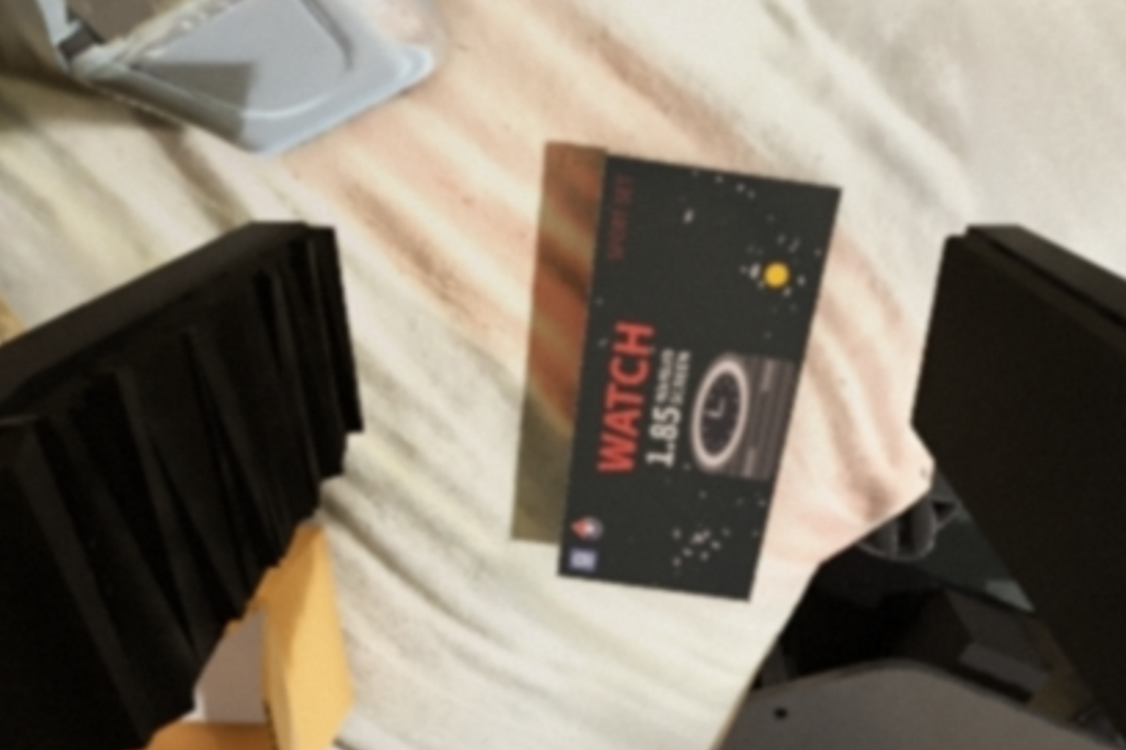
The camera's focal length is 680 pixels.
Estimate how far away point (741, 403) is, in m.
0.29
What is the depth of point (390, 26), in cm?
24.4
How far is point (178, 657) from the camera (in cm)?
5.2
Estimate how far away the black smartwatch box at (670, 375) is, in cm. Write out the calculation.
Actual size ≈ 9.4 cm
Endpoints: (579, 362), (797, 393)
Apparent size = √((797 − 579)² + (393 − 362)²) = 220 px
Depth = focal length × actual size ÷ apparent size = 680 × 9.4 ÷ 220 = 29.1 cm
